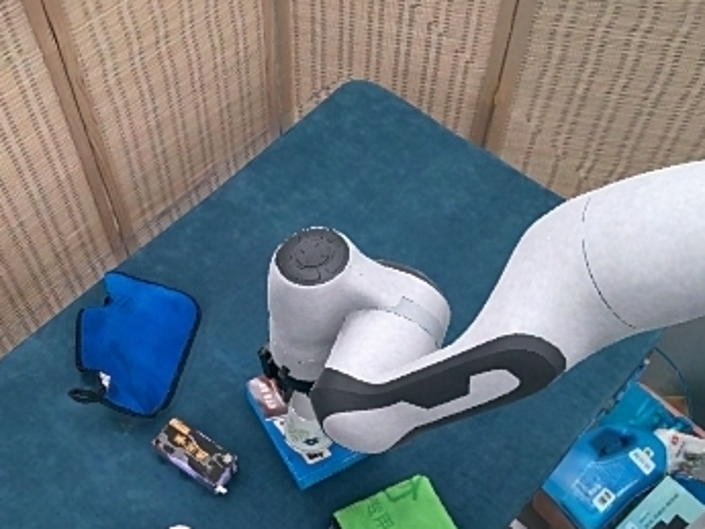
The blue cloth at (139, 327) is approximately 177 millimeters in width.
